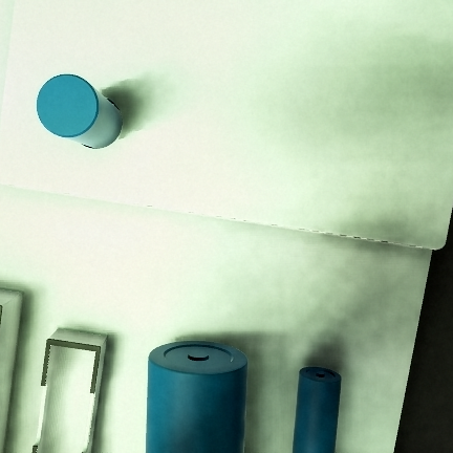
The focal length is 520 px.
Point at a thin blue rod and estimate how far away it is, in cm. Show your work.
Location: (316, 383)
Endpoints: (295, 409), (338, 412)
Apparent size = √((338 − 295)² + (412 − 409)²) = 43 px
Real size ≈ 1.4 cm
Depth = focal length × real size / apparent size = 520 × 1.4 / 43 = 16.9 cm
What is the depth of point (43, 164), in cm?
16.8
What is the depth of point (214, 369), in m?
0.158
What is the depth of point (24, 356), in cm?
18.8
